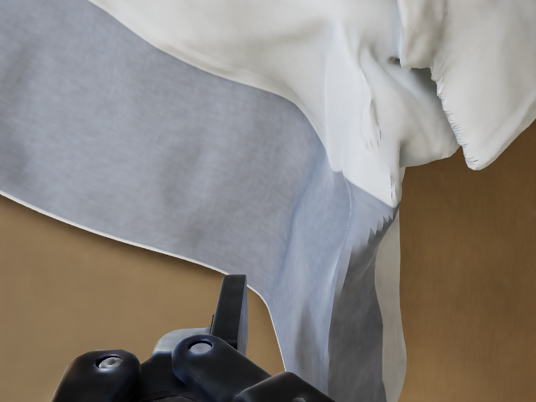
to point at point (127, 21) how must the gripper move in left right and up down
In m, please. Tell me briefly. -> Shift 0.093 m to the left and 0.082 m up.
Could you estimate how far point (259, 100) is from the fingertips of the gripper? In m, please. Tell me briefly. -> I estimate 0.092 m.
How much lateral travel brings the tool tip in line with point (264, 345)? In m, please. Tell me briefly. -> Roughly 0.041 m to the left.
